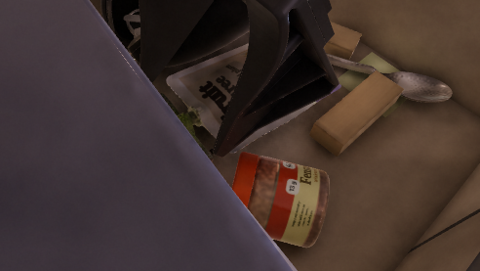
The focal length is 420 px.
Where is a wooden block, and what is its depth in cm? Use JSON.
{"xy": [351, 122], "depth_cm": 28.9}
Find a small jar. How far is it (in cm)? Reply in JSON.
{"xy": [280, 208], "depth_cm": 22.1}
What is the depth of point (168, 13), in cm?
25.5
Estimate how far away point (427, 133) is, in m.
0.31
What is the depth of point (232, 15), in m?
0.30
